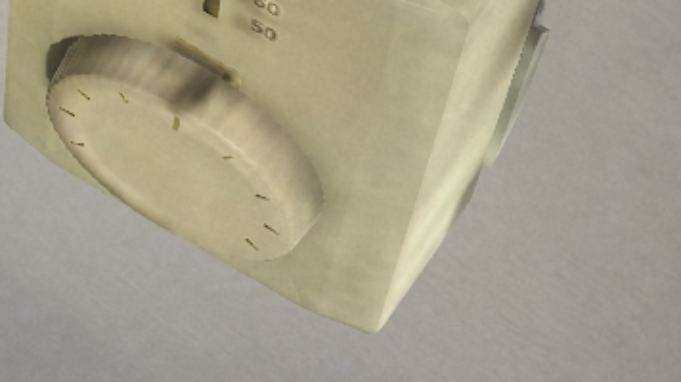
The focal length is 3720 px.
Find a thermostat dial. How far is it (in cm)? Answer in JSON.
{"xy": [219, 193], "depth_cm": 54.6}
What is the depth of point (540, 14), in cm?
55.4
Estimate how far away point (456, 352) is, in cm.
66.9
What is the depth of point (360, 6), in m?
0.49
